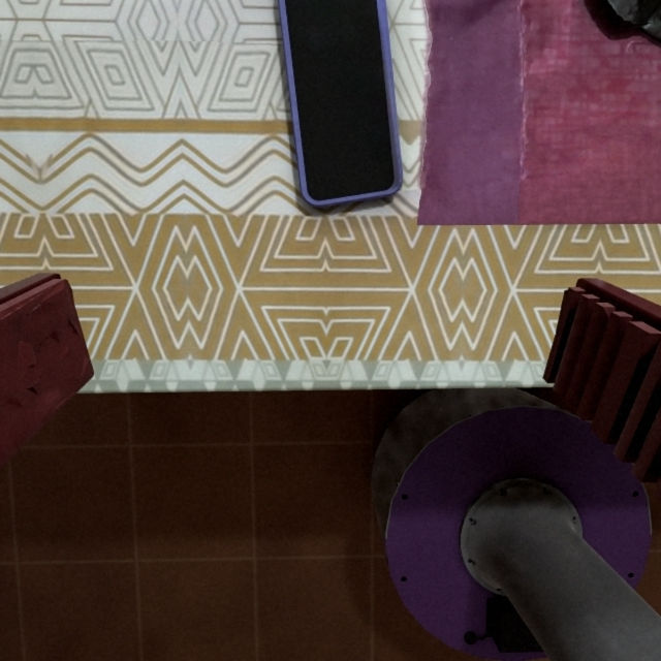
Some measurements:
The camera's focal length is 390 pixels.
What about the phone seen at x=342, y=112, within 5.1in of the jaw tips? No
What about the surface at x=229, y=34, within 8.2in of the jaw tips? No
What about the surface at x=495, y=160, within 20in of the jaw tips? Yes
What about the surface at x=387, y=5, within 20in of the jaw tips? Yes
